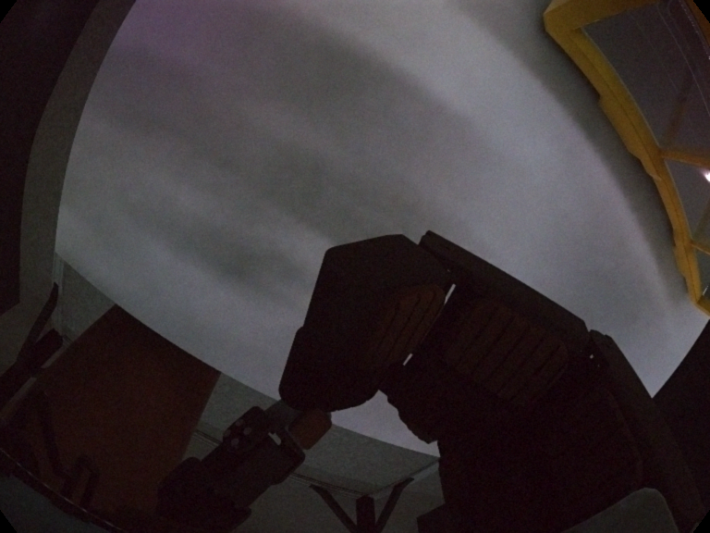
How far away does point (87, 196) sit from the point where this was shot (m)? Format: JSON

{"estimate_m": 0.156}

How far away does point (524, 417) sit from the point where this was shot (m)? Format: JSON

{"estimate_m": 0.060}

How far away does point (226, 337) sit from the point where this was shot (m)? Format: JSON

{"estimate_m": 0.202}

How far away does point (590, 435) sit from the point where this was shot (m)? Format: JSON

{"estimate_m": 0.035}

How far away does point (470, 177) sit from the point where this was shot (m)? Format: JSON

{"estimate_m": 0.162}

How far away does point (263, 249) sit from the point where this was shot (m)? Format: JSON

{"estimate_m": 0.177}

Say the depth of point (311, 21). (Unit: m) Format: JSON

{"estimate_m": 0.125}

